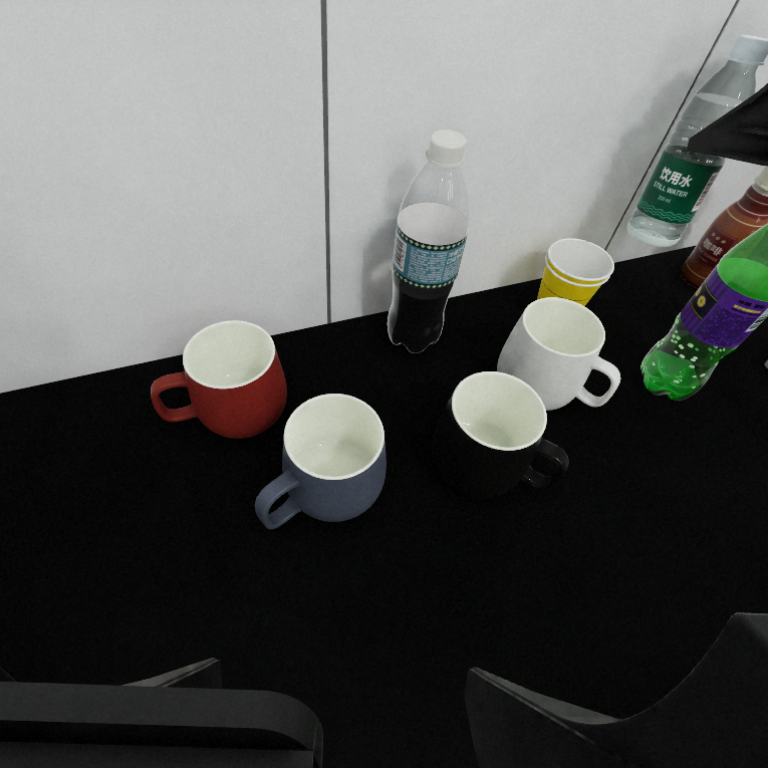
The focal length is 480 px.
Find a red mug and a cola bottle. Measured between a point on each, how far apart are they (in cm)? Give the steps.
Red mug: at (248, 372), depth ≈ 52.4 cm
Cola bottle: at (412, 316), depth ≈ 51.6 cm
Offset across the image ≈ 18.6 cm
Depth offset = 52.4 − 51.6 = 0.8 cm
Total distance = √(offset across the image² + depth offset²) = √(18.6² + 0.8²) = 18.6 cm
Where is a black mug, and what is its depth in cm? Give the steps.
Pixel: (499, 410)
Edges: (488, 371), (505, 492)
Size in pixels = √((505 − 488)² + (492 − 371)²) = 122 px
True size ≈ 11.1 cm
Depth = focal length × true size / size in pixels = 480 × 11.1 / 122 = 43.7 cm
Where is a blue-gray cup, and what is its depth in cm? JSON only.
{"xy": [325, 450], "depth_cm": 47.7}
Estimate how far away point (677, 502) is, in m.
0.473
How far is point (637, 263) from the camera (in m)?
0.702
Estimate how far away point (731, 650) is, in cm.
5.1
